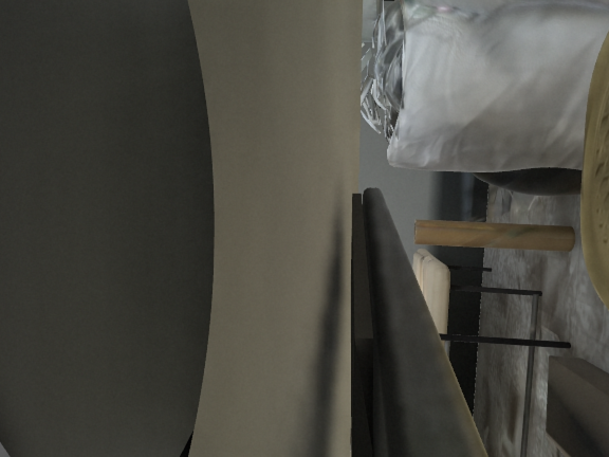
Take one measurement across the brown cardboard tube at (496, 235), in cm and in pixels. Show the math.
Physical size ≈ 54.0 cm
Endpoints: (414, 232), (574, 239)
Size in the image = sqrt((574 - 414)^2 + (239 - 232)^2) = 160 px
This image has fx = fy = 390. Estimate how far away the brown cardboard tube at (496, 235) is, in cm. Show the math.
Depth = focal length * physical size / size in the image = 390 * 54.0 / 160 = 131.6 cm
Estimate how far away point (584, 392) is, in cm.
100.7
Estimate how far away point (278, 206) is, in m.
0.03
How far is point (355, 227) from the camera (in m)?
0.07
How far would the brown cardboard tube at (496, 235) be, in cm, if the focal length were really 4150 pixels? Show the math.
Depth = focal length * physical size / size in the image = 4150 * 54.0 / 160 = 1400.6 cm
